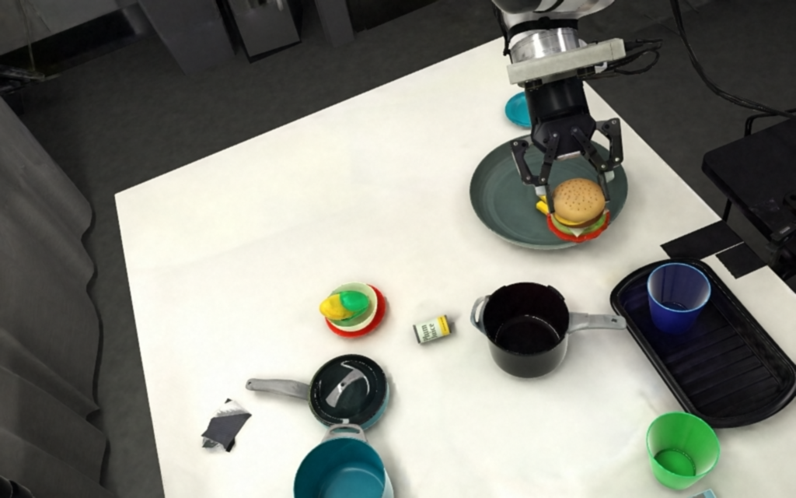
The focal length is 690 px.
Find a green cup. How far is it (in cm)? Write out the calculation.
Position in the image: (672, 462)
Endpoints: (676, 411), (690, 485)
Apparent size = sqrt((690 - 676)**2 + (485 - 411)**2) = 75 px
Actual size ~ 8.4 cm
Distance from the camera = focal length * actual size / apparent size = 690 * 8.4 / 75 = 77.3 cm
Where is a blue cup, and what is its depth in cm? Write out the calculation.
Position in the image: (687, 283)
Endpoints: (679, 263), (679, 332)
Apparent size = 332 - 263 = 69 px
Actual size ~ 9.6 cm
Distance from the camera = focal length * actual size / apparent size = 690 * 9.6 / 69 = 96.0 cm
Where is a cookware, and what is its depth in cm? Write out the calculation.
Position in the image: (357, 384)
Endpoints: (307, 392), (386, 387)
Apparent size = sqrt((386 - 307)**2 + (392 - 387)**2) = 79 px
Actual size ~ 11.2 cm
Distance from the camera = focal length * actual size / apparent size = 690 * 11.2 / 79 = 97.8 cm
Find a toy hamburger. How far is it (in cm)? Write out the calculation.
Position in the image: (570, 214)
Endpoints: (578, 178), (578, 242)
Apparent size = 242 - 178 = 64 px
Actual size ~ 8.3 cm
Distance from the camera = focal length * actual size / apparent size = 690 * 8.3 / 64 = 89.5 cm
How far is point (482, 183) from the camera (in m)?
1.173
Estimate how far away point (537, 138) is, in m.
0.889
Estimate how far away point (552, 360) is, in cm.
91.8
